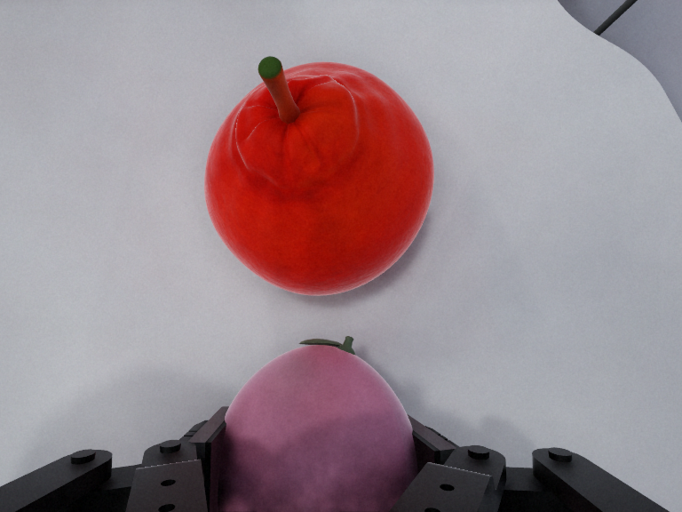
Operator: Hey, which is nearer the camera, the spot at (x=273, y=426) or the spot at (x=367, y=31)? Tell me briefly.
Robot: the spot at (x=273, y=426)
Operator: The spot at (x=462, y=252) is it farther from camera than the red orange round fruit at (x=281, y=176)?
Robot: Yes.
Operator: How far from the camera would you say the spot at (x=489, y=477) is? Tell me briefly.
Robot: Depth: 0.074 m.
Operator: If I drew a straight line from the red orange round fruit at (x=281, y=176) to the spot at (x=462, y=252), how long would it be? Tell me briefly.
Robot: That's roughly 0.106 m.
